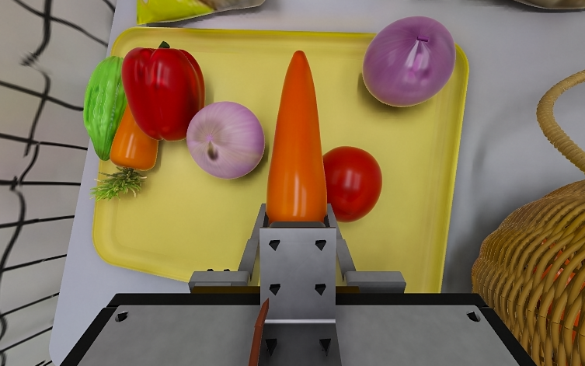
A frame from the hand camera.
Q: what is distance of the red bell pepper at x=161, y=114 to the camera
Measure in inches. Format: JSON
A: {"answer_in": 9.7}
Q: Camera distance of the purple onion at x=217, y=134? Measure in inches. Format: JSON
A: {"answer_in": 9.2}
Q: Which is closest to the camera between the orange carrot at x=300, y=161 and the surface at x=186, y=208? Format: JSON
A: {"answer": "orange carrot at x=300, y=161"}
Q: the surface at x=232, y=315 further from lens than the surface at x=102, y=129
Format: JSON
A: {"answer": false}
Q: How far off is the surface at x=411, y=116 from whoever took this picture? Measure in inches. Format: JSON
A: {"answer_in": 10.3}
